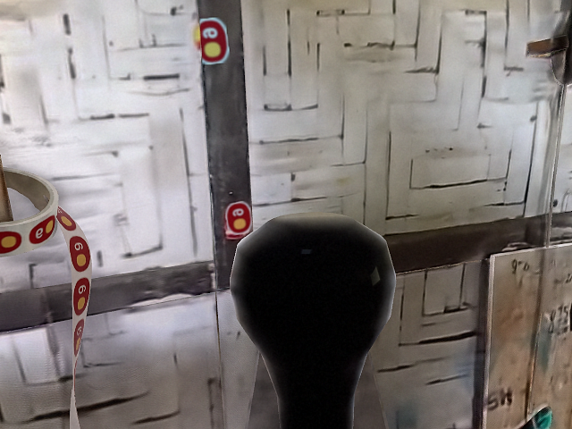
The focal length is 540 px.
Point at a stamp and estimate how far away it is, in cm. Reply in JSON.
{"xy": [306, 299], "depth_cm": 10.0}
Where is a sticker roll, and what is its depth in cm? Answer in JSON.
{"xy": [30, 234], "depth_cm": 45.8}
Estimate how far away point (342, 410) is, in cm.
11.7
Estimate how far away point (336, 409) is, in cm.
11.6
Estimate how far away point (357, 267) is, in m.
0.10
